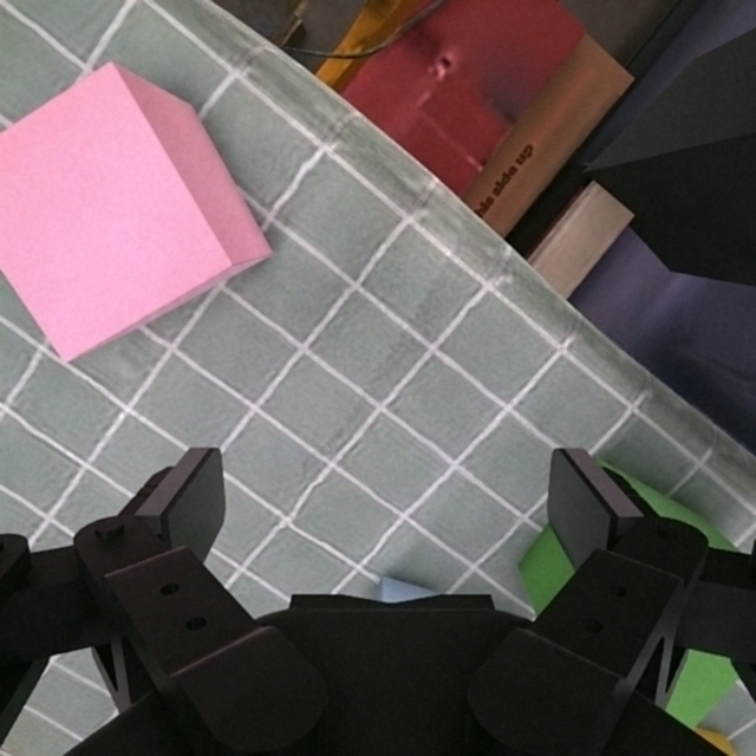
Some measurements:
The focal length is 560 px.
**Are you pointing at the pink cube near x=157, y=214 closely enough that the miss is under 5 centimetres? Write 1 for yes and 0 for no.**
0

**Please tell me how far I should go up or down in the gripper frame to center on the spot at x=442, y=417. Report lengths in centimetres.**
For the arm to point straight at the spot at x=442, y=417, its up/down shift in gripper coordinates is 2.7 centimetres down.

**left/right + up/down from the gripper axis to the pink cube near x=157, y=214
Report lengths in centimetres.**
The gripper should go 7.3 centimetres left and 6.7 centimetres up.

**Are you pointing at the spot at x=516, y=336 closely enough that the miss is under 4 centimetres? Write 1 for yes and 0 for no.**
0

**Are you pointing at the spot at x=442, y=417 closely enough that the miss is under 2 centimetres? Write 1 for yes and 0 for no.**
0

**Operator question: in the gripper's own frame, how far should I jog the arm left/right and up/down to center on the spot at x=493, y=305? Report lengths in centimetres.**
The alignment correction needed for the spot at x=493, y=305 in the tool frame is 5.0 centimetres right and 2.8 centimetres up.

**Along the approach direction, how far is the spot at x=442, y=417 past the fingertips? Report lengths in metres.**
0.118 metres along the approach axis.

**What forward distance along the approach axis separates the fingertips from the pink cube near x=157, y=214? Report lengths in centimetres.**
4.8 centimetres from the fingertips.

